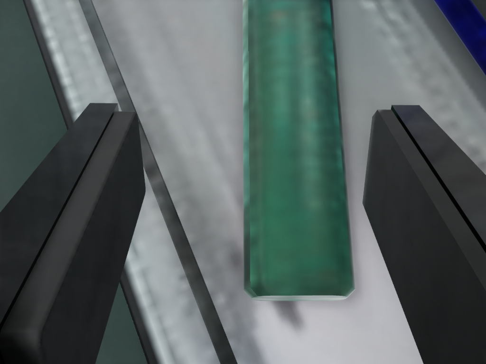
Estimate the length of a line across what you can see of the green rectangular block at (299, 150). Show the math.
True span ≈ 2.0 cm
Endpoints: (243, 150), (344, 150)
Span in the image = 344 - 243 = 101 px
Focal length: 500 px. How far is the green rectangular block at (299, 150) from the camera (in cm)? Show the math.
Depth = focal length × true span / span in the image = 500 × 2.0 / 101 = 9.9 cm
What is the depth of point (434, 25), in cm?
12.1
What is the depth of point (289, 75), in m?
0.104
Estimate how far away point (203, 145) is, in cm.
11.0
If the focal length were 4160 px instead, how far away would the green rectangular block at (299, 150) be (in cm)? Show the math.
Depth = focal length × true span / span in the image = 4160 × 2.0 / 101 = 82.4 cm
